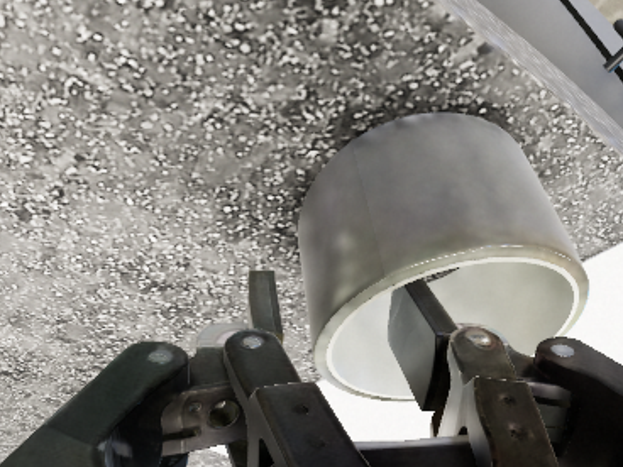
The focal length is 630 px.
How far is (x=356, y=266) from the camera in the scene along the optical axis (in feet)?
0.518

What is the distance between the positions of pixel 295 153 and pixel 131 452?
0.358 ft

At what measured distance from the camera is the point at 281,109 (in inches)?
6.80

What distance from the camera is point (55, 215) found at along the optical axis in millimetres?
196

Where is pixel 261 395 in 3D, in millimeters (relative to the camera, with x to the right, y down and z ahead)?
(-8, 26, 100)

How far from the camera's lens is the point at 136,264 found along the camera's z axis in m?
0.219

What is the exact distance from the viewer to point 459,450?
0.323 ft

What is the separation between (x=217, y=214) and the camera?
203mm

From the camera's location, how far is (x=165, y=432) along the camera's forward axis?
118 millimetres

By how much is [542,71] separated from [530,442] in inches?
5.11

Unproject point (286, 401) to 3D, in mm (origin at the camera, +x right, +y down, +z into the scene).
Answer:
(-4, 27, 98)

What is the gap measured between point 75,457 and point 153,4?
10.8 centimetres

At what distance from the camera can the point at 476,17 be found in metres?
0.168

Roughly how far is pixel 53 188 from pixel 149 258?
0.045m

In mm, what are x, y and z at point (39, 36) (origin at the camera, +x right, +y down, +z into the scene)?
(-69, -51, 145)

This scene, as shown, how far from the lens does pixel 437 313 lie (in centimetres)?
14.8
